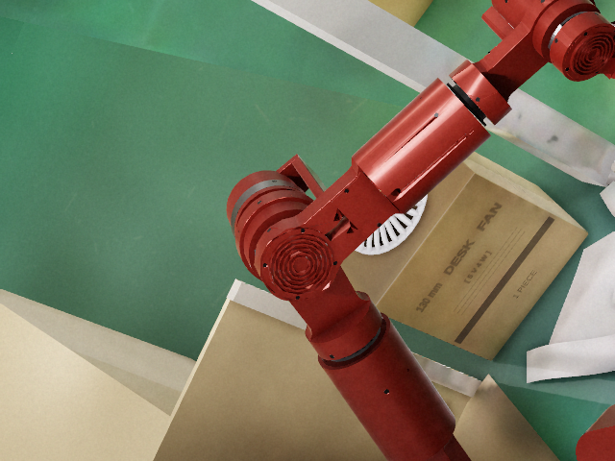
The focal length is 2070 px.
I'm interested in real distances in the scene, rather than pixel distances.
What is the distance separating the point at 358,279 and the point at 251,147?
51.1 centimetres

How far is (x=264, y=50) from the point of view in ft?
8.541

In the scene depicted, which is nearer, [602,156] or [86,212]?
[602,156]

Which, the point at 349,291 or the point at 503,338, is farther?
the point at 503,338

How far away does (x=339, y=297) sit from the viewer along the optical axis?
162.1 cm

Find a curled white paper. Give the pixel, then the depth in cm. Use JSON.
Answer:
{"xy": [585, 351], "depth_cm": 212.1}

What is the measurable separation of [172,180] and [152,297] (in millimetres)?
156

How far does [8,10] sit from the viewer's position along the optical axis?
3003 mm

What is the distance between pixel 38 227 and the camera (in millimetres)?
2800

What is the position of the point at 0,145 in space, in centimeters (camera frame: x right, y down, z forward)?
(-43.3, -12.0, 291.5)

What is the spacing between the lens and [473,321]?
84.86 inches

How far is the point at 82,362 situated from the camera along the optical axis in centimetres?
206.7

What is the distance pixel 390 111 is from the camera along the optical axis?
2423 mm

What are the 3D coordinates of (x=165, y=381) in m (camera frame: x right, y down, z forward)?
(-0.150, 0.161, 2.192)

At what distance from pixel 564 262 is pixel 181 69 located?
724mm

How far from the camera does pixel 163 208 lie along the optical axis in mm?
2640

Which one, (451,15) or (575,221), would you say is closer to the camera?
(575,221)

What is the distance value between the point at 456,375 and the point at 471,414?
0.052 m
